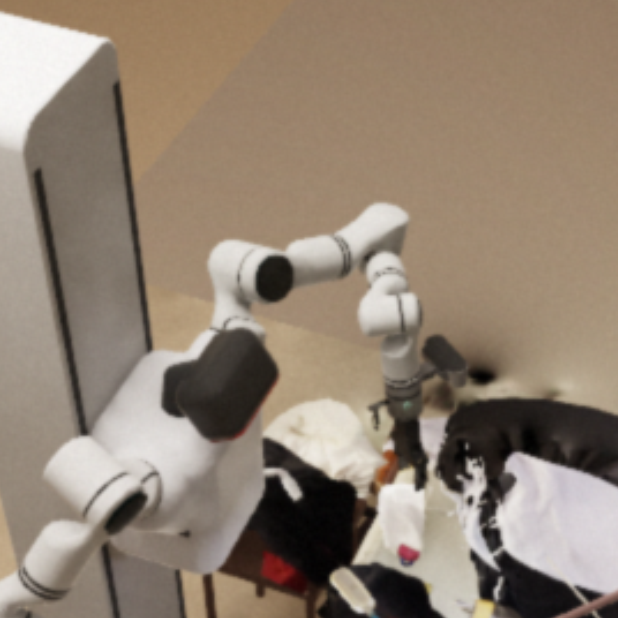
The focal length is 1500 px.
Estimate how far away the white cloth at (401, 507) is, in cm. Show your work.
Physical size ~ 10.1 cm
Edges: (401, 484), (401, 544)
Size in the image = 544 - 484 = 60 px
Distance = focal length * physical size / size in the image = 1500 * 10.1 / 60 = 252.5 cm
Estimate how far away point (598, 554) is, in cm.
224.2
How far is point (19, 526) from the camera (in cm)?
221.5
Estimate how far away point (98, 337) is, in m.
1.99
